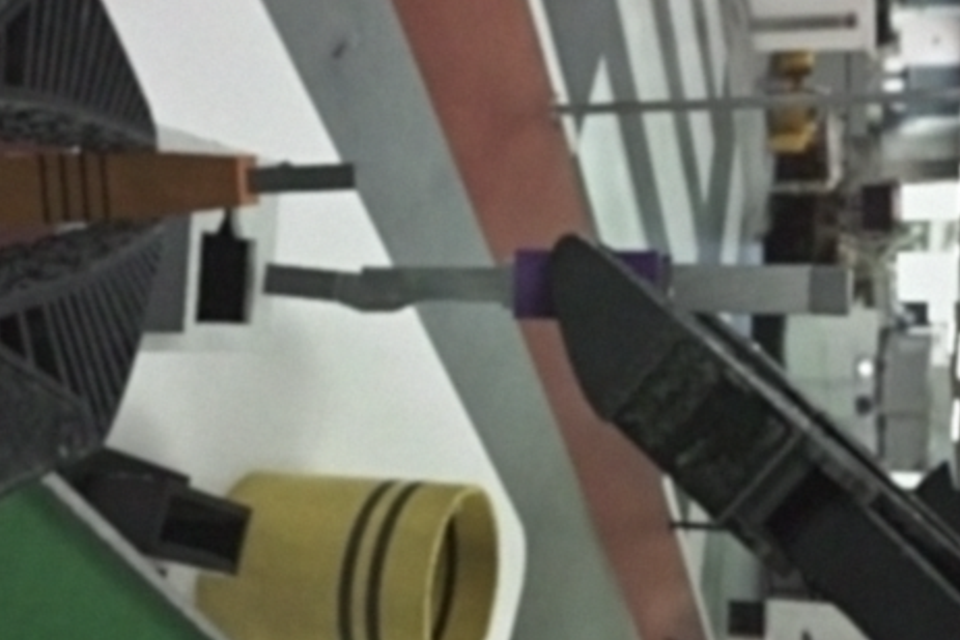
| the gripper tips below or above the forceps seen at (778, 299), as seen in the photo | above |
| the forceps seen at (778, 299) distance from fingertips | 149 millimeters |
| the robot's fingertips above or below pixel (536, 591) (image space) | above |
